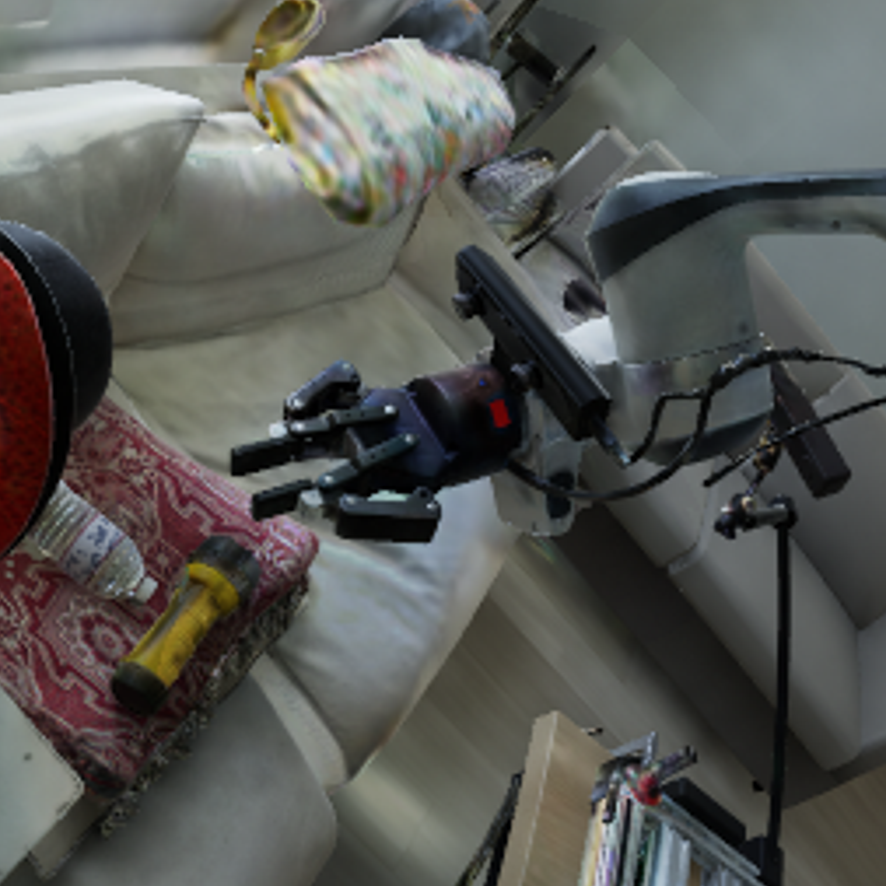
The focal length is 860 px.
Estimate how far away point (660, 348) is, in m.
0.486
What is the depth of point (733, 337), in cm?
47.2
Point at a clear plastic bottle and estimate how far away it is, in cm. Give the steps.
Location: (82, 530)
Opposite edges: (66, 573), (110, 521)
Size in pixels = sqrt((110 - 66)**2 + (573 - 521)**2) = 68 px
Physical size ~ 6.7 cm
Depth = focal length * physical size / size in pixels = 860 * 6.7 / 68 = 84.7 cm
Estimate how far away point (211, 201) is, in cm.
108.1
